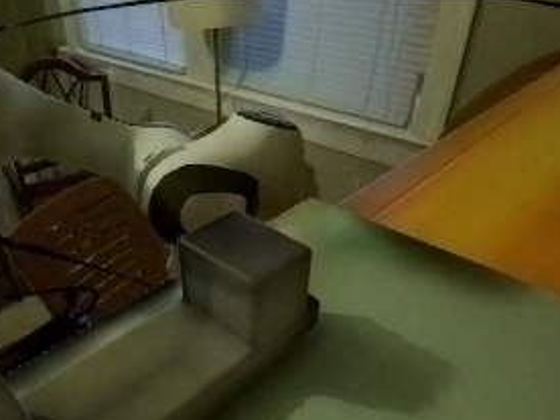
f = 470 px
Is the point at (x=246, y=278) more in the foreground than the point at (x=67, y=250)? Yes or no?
Yes
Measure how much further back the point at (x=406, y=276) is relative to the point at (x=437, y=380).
51 millimeters
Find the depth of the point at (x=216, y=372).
139 millimeters
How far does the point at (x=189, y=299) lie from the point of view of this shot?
163 millimeters
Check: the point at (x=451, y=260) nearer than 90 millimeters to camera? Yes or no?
No
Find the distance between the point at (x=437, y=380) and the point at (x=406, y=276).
58 millimeters
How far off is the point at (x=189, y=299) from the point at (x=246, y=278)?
35 millimeters
